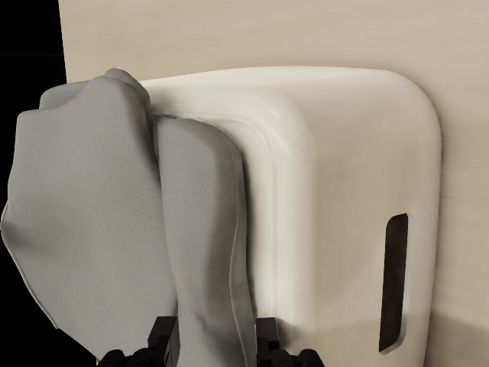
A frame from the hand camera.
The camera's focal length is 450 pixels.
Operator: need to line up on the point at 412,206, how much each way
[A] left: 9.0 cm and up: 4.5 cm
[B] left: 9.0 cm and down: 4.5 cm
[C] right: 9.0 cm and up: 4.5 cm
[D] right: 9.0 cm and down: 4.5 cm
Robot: C
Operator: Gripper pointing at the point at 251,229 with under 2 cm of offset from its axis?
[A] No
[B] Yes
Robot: A
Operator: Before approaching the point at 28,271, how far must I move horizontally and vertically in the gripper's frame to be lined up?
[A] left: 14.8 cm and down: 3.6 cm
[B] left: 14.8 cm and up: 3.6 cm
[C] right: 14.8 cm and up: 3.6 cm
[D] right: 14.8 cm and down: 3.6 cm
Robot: A
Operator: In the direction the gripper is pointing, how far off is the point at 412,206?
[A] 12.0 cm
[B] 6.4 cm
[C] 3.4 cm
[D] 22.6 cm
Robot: C
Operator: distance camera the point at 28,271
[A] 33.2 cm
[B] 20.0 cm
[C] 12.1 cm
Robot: A
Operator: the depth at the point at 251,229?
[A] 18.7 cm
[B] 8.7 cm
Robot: A
